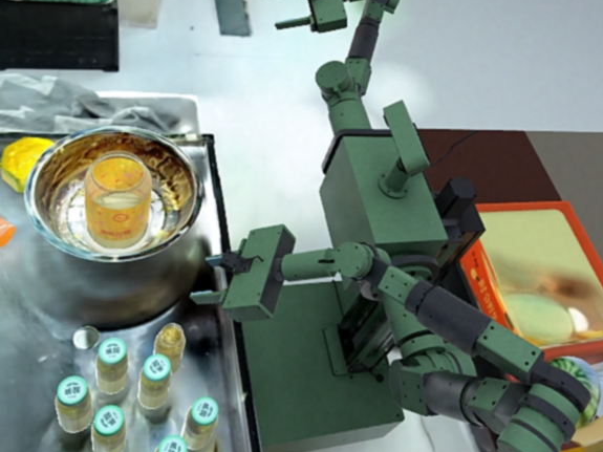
[INFO] real width of the clear plastic tub at (114, 217): 0.14 metres.
[INFO] the filled jar at (67, 414) depth (from camera): 1.09 metres.
